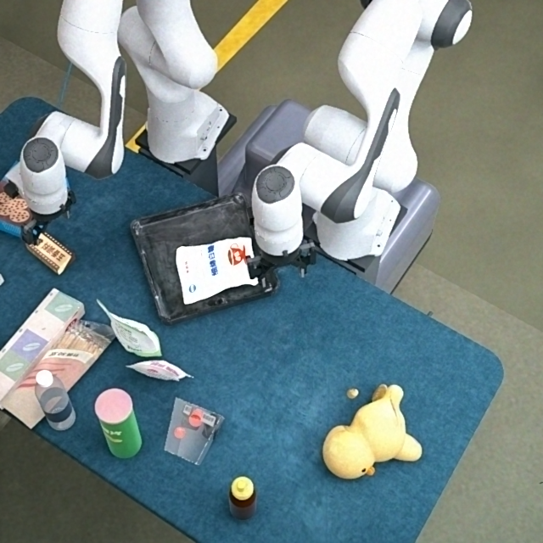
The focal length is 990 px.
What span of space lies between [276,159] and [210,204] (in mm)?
616

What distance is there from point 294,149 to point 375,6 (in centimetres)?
29.1

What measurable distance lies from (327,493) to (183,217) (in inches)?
29.45

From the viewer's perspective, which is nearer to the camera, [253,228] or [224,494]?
[224,494]

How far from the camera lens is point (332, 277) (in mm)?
2306

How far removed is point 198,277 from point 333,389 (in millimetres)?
408

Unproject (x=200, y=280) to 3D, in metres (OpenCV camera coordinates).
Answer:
(-0.162, 0.020, 2.273)

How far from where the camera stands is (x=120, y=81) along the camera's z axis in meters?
1.922

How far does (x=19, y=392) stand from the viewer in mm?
2111

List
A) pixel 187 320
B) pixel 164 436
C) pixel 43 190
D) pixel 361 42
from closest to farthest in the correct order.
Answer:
pixel 361 42, pixel 43 190, pixel 164 436, pixel 187 320

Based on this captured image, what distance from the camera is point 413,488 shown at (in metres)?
2.053

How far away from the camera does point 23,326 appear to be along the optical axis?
2.182 metres

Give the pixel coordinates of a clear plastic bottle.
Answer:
[56,409]

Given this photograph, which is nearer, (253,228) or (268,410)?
(268,410)

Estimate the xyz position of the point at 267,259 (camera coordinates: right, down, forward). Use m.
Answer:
(-0.007, -0.023, 1.880)

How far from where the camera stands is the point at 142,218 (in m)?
2.342

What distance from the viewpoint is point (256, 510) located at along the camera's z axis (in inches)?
79.73

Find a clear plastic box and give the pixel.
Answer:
(186, 442)

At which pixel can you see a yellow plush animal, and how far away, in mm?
(356, 449), 1996 mm

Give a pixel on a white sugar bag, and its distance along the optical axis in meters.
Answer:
(199, 281), 2.273 meters

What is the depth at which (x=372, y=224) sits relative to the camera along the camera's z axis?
225.4 cm
